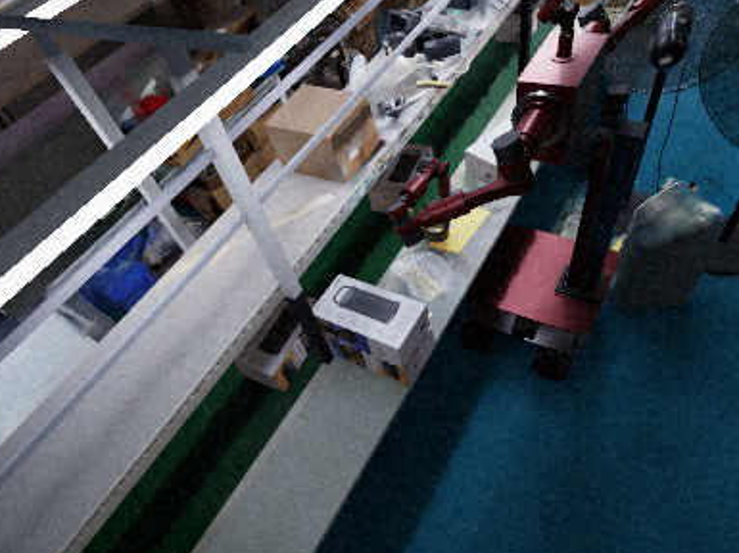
Determine whether the clear plastic bag at <429, 269> is positioned farther from the camera than the printed speaker box at <346, 321>. Format: JSON
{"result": true}
From where the camera sits, does point <586, 45> lie nearer than point <605, 244>? Format: JSON
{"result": true}
Which is at less depth: point <576, 306> or point <540, 98>? Format: JSON
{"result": "point <540, 98>"}
Distance, point <605, 244> to the printed speaker box at <346, 321>? (Unit: metres) Format: JSON
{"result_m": 1.12}
